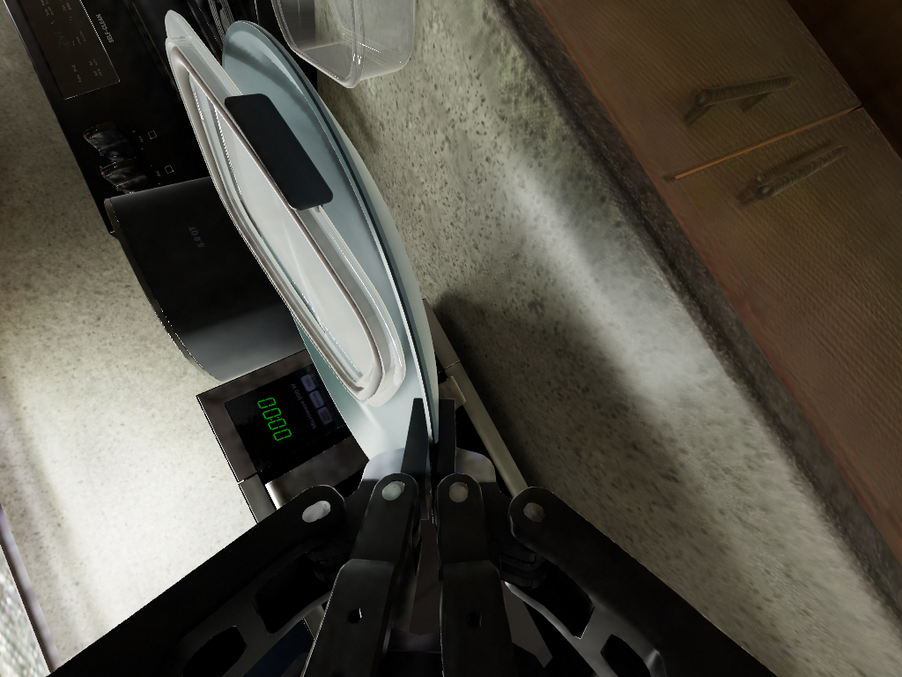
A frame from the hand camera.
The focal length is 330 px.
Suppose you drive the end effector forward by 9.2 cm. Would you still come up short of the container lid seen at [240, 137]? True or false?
false
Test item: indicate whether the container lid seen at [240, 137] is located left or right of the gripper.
left
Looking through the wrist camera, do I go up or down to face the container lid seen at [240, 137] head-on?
up
